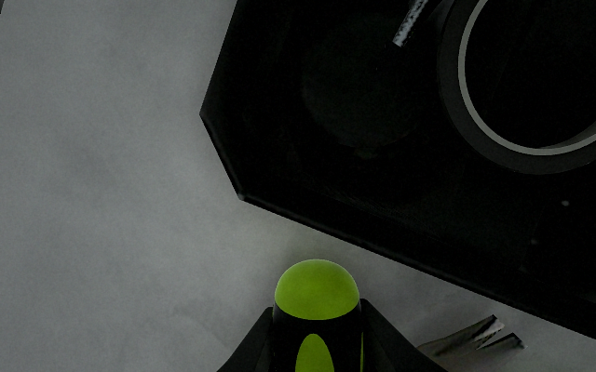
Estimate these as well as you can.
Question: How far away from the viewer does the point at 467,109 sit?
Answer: about 7 centimeters

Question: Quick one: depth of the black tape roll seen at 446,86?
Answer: about 7 centimeters

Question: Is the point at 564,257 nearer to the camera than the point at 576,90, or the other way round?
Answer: the point at 576,90

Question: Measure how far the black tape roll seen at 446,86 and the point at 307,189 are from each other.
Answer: about 4 centimeters

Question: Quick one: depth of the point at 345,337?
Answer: about 8 centimeters

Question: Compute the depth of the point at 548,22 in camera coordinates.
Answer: about 7 centimeters

